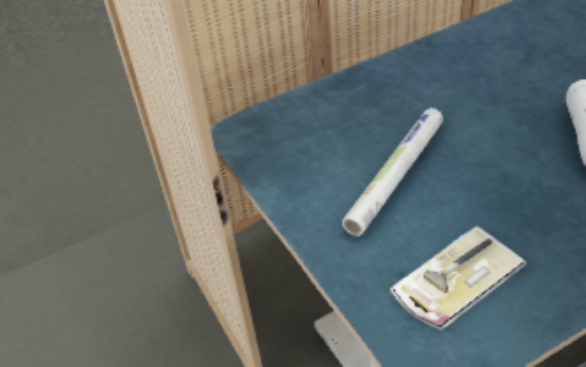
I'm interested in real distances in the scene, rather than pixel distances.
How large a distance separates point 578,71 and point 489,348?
67.1cm

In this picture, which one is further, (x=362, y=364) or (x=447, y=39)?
(x=362, y=364)

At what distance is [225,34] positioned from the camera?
5.431ft

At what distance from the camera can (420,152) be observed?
4.089ft

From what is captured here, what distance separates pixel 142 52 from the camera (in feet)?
4.426

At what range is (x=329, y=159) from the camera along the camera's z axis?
1253 mm

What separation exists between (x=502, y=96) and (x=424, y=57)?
0.192 metres

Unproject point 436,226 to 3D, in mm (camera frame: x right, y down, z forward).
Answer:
(228, 69, 1118)

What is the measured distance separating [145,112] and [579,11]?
38.00 inches

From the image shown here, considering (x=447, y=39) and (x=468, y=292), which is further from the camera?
(x=447, y=39)

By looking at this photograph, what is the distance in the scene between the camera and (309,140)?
1296 mm

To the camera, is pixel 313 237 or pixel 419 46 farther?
pixel 419 46

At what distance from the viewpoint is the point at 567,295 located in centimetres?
100.3

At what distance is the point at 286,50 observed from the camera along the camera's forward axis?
1.793 m

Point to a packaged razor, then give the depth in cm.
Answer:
(463, 263), 103.4 cm

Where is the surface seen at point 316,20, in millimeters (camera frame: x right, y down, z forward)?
(60, -406, 1791)

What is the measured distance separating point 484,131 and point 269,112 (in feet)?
1.318

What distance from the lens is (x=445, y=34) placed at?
1.504 m
